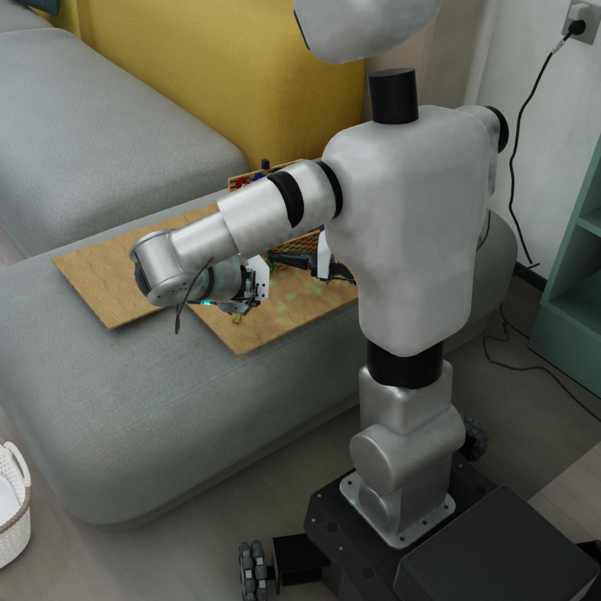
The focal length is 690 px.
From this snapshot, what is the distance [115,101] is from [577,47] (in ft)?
4.098

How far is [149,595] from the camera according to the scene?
4.109 ft

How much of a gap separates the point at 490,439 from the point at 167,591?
0.776 metres

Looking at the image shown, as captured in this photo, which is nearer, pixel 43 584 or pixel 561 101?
pixel 43 584

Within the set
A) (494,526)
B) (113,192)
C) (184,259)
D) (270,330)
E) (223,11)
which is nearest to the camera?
(184,259)

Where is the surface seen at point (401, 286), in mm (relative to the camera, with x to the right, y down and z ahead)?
(138, -19, 946)

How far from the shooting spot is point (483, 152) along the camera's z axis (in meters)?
0.940

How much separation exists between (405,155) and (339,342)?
1.866 feet

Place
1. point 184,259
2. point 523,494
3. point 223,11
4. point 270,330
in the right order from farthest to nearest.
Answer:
point 223,11 > point 523,494 > point 270,330 > point 184,259

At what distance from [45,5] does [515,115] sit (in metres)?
1.760

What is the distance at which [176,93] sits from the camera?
209.2 centimetres

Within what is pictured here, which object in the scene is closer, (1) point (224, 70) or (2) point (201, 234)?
(2) point (201, 234)

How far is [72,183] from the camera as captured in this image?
1.653 m

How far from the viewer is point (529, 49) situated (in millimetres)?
1770

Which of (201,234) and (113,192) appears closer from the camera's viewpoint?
(201,234)

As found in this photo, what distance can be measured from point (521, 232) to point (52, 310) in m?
1.334

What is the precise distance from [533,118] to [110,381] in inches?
51.51

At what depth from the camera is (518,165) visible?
1928 millimetres

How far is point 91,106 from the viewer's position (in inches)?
76.88

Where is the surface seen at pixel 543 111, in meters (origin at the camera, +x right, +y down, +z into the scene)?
(0.636, -0.494, 1.803)

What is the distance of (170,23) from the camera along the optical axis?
198.3 cm

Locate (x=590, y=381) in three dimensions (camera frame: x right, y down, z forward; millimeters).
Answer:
(712, 199, 1694)

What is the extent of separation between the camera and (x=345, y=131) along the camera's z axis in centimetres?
91.6
